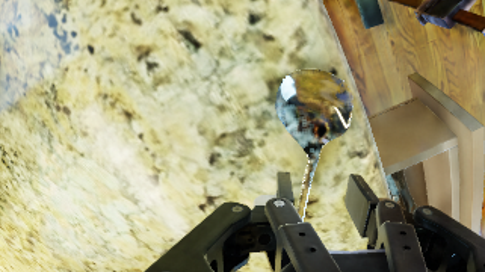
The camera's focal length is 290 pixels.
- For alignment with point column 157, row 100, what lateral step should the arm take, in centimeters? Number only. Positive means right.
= -9.6
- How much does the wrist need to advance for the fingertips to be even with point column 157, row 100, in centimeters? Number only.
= 1.3
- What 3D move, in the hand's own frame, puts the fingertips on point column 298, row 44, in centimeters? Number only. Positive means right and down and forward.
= -1.2, -8.2, +0.6
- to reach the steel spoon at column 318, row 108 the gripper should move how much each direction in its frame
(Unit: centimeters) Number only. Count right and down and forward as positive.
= +0.0, -4.5, +1.4
